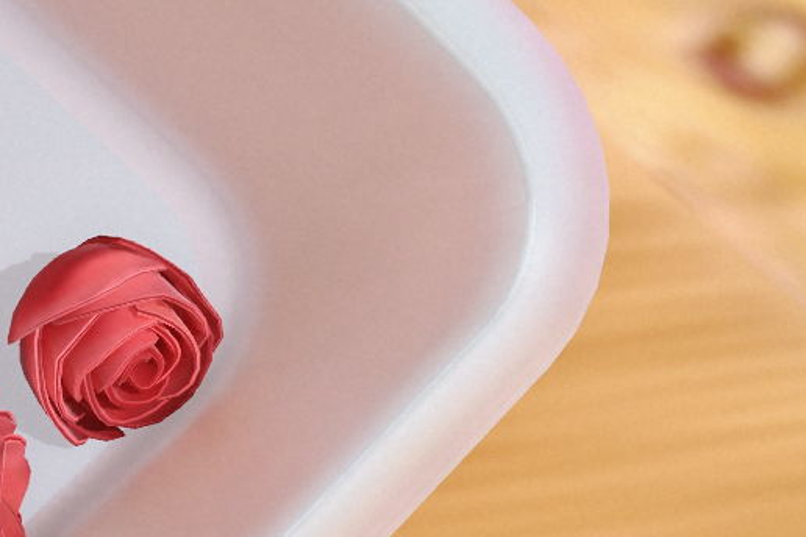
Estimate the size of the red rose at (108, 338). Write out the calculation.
Actual size ≈ 2.9 cm
Opposite edges: (33, 393), (192, 279)
Apparent size = √((192 - 33)² + (393 - 279)²) = 196 px
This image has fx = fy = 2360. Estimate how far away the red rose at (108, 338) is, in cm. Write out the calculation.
Depth = focal length · actual size / apparent size = 2360 · 2.9 / 196 = 34.9 cm
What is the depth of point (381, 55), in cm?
34.0
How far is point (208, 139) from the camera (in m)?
0.379
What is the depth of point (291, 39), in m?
0.352
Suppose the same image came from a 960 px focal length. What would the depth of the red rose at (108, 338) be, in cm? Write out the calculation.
Depth = focal length · actual size / apparent size = 960 · 2.9 / 196 = 14.2 cm
